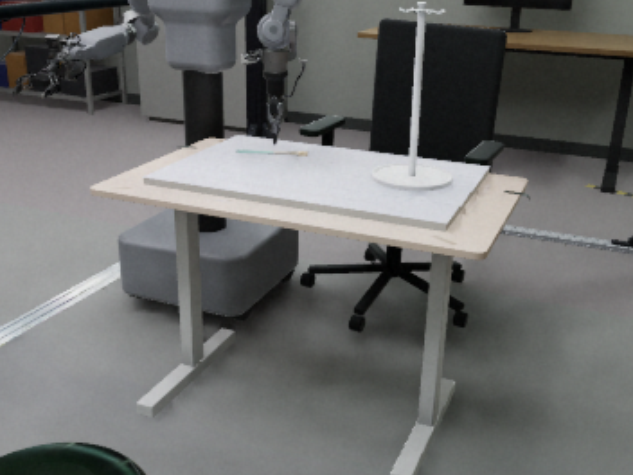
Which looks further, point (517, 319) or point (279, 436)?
point (517, 319)

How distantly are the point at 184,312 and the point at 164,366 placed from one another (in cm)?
23.1

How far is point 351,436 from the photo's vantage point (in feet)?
6.424

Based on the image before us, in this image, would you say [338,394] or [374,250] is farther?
[374,250]

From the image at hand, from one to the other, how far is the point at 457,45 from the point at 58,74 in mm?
1291

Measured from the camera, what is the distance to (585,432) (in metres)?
1.993

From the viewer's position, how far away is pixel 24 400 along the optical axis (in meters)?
2.081

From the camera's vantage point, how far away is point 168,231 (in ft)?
8.449

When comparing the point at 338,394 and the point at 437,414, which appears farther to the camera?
the point at 338,394

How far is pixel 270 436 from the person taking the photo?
1951mm

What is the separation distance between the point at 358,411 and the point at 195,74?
1.147m

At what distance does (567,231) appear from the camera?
3.407 meters

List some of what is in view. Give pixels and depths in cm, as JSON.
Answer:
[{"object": "white hook stand", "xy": [432, 180], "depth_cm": 190.3}]

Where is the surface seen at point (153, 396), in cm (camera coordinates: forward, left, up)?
(204.4, 44.1, -43.2)

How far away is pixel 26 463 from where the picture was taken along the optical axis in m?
1.172

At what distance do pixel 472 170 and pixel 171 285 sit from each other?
1.054m

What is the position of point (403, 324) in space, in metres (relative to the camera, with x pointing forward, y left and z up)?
(2.539, -0.294, -0.294)

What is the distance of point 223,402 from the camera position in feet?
6.863
